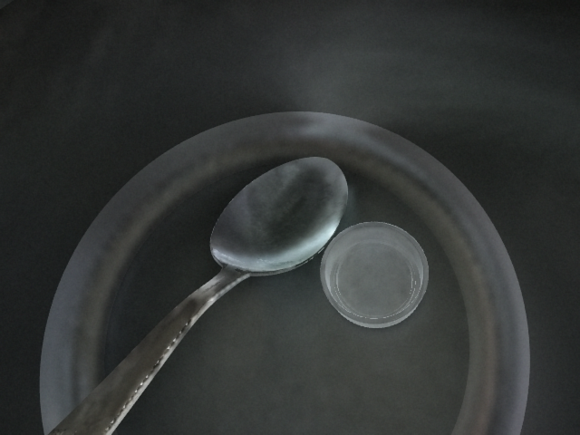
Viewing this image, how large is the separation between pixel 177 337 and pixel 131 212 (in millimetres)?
82

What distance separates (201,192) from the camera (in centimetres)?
15.6

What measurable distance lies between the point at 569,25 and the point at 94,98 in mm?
113

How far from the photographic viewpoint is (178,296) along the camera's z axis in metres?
0.140

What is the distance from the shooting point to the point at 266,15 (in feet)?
0.376

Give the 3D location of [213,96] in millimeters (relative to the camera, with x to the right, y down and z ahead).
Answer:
(-24, -39, 139)

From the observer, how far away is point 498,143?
0.097 metres

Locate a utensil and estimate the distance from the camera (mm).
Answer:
(282, 201), 140 mm

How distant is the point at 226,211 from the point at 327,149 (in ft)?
0.144

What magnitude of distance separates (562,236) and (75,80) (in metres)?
0.122

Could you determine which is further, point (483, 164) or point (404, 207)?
point (404, 207)

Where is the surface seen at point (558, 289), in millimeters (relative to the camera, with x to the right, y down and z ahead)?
(53, 14, 85)

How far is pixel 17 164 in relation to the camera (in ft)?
0.383

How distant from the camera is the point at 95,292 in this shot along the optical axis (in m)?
0.145

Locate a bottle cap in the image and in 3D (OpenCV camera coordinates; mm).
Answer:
(362,271), at (22, 16, 129)

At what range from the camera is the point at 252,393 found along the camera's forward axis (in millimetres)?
122

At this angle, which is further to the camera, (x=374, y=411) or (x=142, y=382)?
(x=374, y=411)

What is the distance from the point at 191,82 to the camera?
0.133m

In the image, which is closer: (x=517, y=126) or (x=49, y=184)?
(x=517, y=126)
